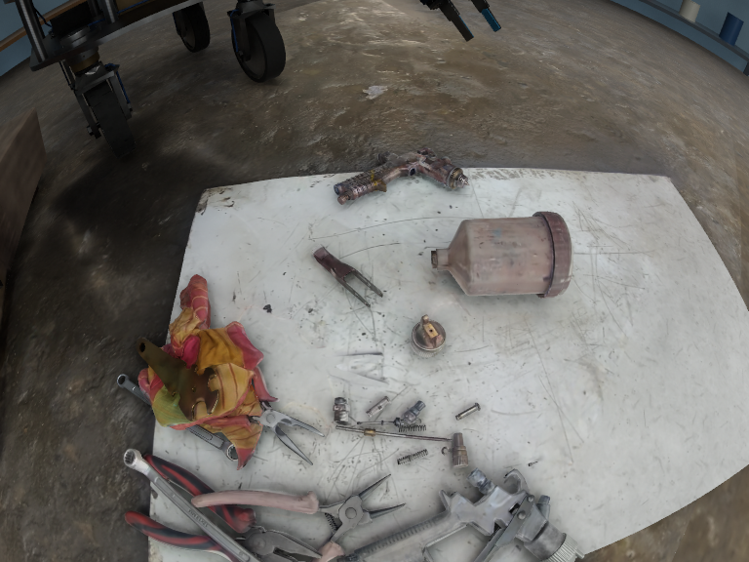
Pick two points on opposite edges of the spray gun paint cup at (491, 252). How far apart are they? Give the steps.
Real size ≈ 7.9 cm
Endpoints: (490, 218), (493, 294)
Apparent size = √((493 − 490)² + (294 − 218)²) = 76 px
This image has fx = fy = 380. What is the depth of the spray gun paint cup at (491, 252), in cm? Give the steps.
Depth = focal length × real size ÷ apparent size = 380 × 7.9 ÷ 76 = 39.5 cm
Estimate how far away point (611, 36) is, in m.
1.14
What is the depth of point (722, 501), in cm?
26.1
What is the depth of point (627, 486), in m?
0.29
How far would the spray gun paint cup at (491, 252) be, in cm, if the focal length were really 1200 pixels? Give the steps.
Depth = focal length × real size ÷ apparent size = 1200 × 7.9 ÷ 76 = 124.7 cm
